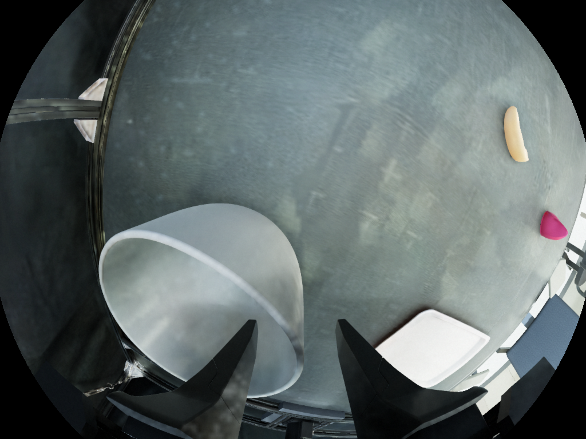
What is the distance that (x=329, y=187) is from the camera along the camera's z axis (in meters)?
0.163

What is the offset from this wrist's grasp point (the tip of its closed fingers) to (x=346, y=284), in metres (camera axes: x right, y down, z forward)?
(0.049, 0.005, 0.089)

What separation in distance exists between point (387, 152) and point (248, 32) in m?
0.157

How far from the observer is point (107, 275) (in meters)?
0.085

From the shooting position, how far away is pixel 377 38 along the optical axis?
0.116m

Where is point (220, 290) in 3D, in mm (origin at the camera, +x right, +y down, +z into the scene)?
(-70, 69, 186)

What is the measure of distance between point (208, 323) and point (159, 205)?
0.126 m

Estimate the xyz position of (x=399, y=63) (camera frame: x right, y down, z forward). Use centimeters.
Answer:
(8.7, -12.7, 12.2)

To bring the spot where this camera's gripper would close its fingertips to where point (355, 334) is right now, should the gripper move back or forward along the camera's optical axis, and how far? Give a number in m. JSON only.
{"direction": "back", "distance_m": 0.018}

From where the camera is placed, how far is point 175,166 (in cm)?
17.0

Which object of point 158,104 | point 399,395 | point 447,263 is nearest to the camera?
point 399,395

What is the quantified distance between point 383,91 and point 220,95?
0.133m

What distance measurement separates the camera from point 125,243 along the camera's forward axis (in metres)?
0.085

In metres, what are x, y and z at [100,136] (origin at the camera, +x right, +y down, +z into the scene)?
(-0.230, -0.100, 0.159)

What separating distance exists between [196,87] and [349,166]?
0.150 m

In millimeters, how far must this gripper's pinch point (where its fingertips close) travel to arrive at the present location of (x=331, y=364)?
204

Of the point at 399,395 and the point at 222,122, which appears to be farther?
the point at 222,122

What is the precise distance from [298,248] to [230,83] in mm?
155

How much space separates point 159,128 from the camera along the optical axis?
0.159 metres

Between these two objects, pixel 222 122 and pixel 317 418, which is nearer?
pixel 222 122

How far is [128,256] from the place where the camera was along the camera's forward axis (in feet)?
0.325

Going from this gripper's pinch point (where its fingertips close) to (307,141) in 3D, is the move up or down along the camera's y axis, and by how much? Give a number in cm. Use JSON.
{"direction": "up", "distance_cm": 11.7}

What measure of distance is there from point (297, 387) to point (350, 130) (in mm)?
368

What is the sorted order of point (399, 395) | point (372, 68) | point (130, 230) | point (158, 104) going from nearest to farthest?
point (399, 395) < point (130, 230) < point (372, 68) < point (158, 104)

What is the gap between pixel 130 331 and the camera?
0.099m

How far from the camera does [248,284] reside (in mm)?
66

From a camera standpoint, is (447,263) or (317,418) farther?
(317,418)
